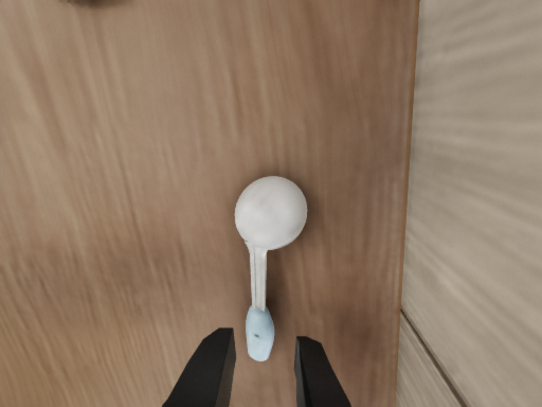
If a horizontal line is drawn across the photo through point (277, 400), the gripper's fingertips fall above it.
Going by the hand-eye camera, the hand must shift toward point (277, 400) down.
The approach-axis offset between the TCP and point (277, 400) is 1 inch.
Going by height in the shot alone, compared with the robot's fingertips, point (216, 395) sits lower.
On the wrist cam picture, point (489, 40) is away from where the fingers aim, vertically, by 5 inches up.
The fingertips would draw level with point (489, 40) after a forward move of 1 inch.
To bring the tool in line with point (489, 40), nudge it right.
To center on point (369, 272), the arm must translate right.
